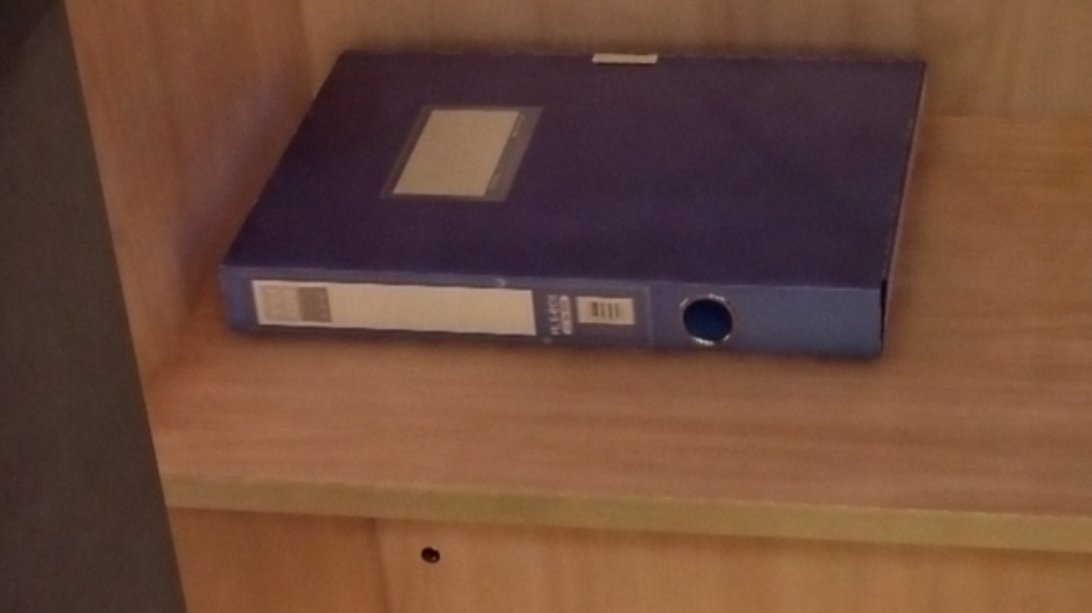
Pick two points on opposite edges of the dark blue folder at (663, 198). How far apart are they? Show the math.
True size ≈ 32.0 cm
Endpoints: (266, 184), (906, 208)
Size in pixels = √((906 - 266)² + (208 - 184)²) = 640 px
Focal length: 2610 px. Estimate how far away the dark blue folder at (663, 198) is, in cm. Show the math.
Depth = focal length × true size / size in pixels = 2610 × 32.0 / 640 = 130.5 cm
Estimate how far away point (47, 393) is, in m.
0.532
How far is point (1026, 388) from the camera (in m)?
1.178
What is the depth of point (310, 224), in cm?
127.8
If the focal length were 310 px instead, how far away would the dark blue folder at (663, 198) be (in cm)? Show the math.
Depth = focal length × true size / size in pixels = 310 × 32.0 / 640 = 15.5 cm
